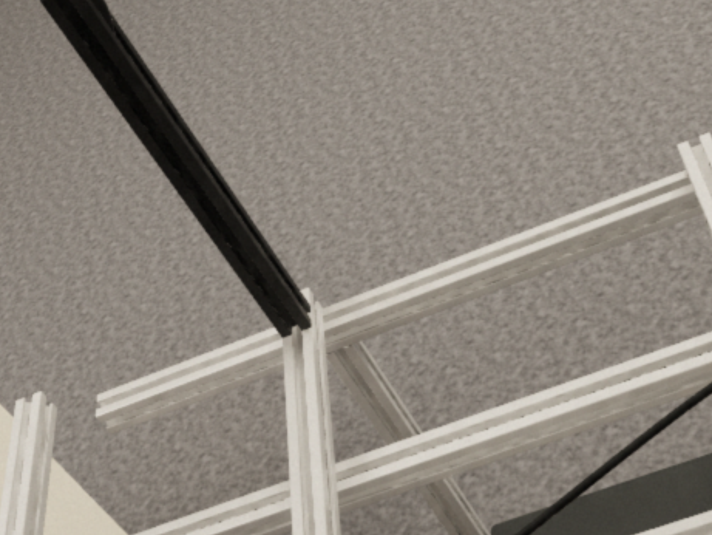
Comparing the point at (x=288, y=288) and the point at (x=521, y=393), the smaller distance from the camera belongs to the point at (x=288, y=288).
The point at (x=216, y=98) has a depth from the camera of 2.2 m.
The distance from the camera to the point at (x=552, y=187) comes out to 1.7 m.
